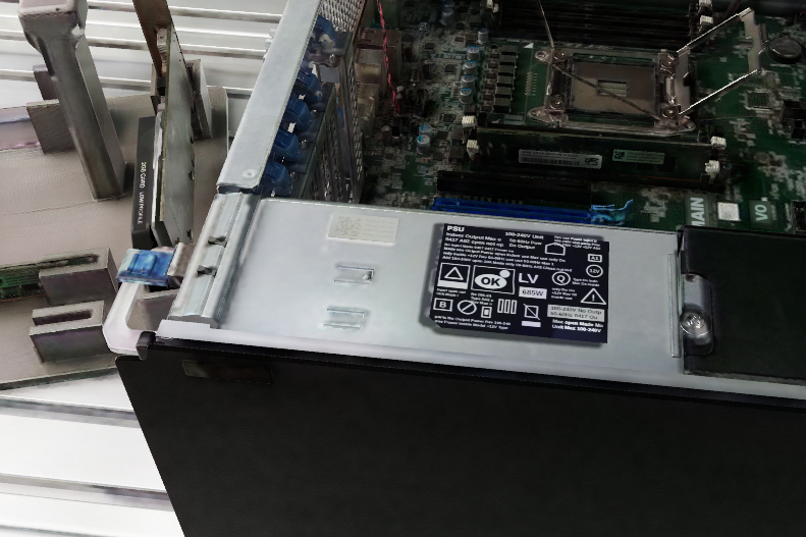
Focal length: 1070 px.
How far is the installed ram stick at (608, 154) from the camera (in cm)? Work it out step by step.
Actual size ≈ 13.2 cm
Endpoints: (477, 143), (707, 163)
Size in the image = √((707 − 477)² + (163 − 143)²) = 231 px
Depth = focal length × actual size / size in the image = 1070 × 13.2 / 231 = 61.1 cm
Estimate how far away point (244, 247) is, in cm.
39.9
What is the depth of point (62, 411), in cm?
55.2
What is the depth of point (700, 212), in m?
0.608
